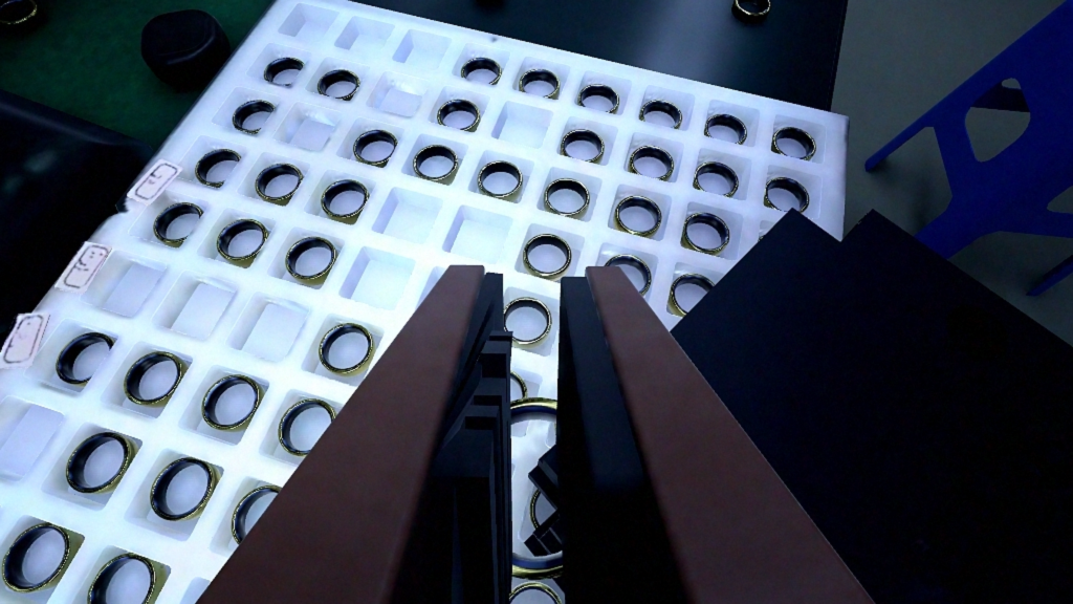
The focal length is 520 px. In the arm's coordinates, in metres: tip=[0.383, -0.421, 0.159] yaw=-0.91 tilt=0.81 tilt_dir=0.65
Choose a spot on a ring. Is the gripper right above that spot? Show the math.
Ring: pixel (513, 171)
Where the gripper would land: (526, 481)
Gap right in the picture: about -0.009 m
Gap up in the picture: about 0.154 m
Picture right, in the arm's axes = (cos(yaw), sin(yaw)) = (cos(-0.91), sin(-0.91)) = (0.614, -0.790)
Picture up, in the arm's axes = (-sin(yaw), cos(yaw)) = (0.790, 0.614)
Move = gap right * picture right + gap up * picture up = -0.009 * (0.614, -0.790) + 0.154 * (0.790, 0.614) = (0.116, 0.102) m
Target = tip + move = (0.383, -0.421) + (0.116, 0.102) = (0.499, -0.319) m
Length of the move = sqrt(0.116^2 + 0.102^2) = 0.154 m
Lined up (within 0.02 m)? 0.154 >= 0.02, so no
